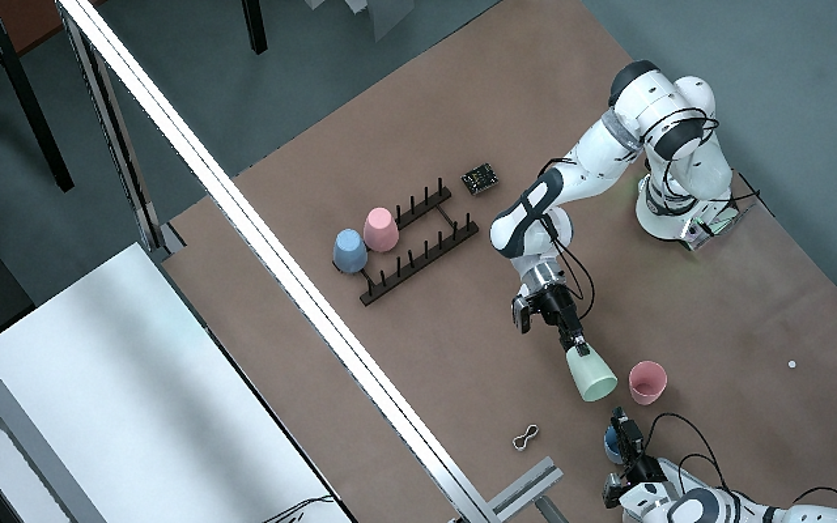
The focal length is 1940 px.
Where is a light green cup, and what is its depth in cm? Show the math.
Pixel: (594, 379)
Edge pixels: (574, 379), (605, 363)
Apparent span = sqrt((605 - 574)^2 + (379 - 363)^2) = 35 px
Physical span: about 7.2 cm
Depth = focal length * physical span / apparent span = 1940 * 7.2 / 35 = 399.1 cm
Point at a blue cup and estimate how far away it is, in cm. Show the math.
Pixel: (349, 256)
Edge pixels: (333, 251), (365, 251)
Apparent span = 365 - 333 = 32 px
Physical span: about 7.3 cm
Depth = focal length * physical span / apparent span = 1940 * 7.3 / 32 = 442.6 cm
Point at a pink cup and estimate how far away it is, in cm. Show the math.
Pixel: (648, 378)
Edge pixels: (631, 392), (664, 370)
Apparent span = sqrt((664 - 631)^2 + (392 - 370)^2) = 40 px
Physical span: about 8.9 cm
Depth = focal length * physical span / apparent span = 1940 * 8.9 / 40 = 431.6 cm
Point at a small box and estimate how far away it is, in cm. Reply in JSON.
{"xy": [488, 177], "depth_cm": 453.4}
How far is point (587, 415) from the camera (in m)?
4.334
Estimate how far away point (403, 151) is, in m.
4.589
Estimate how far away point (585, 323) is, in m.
4.417
